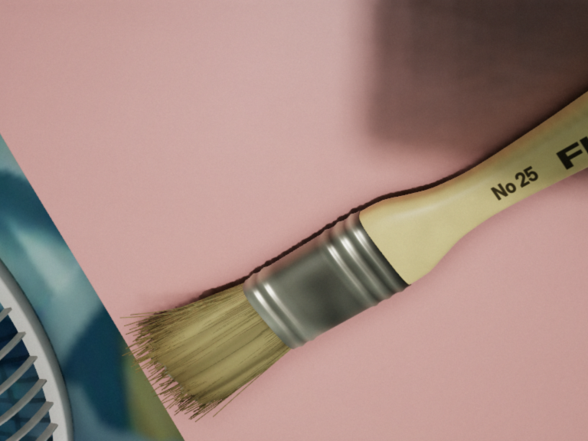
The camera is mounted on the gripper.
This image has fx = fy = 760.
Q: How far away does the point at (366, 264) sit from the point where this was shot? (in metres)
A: about 0.211 metres
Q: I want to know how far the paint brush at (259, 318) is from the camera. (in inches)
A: about 8.9 inches
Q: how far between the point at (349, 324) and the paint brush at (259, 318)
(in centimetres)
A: about 2.9 centimetres
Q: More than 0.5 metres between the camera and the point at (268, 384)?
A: no
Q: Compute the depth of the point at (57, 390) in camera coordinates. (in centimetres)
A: about 29.3 centimetres
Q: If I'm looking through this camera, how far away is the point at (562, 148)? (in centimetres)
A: about 18.8 centimetres
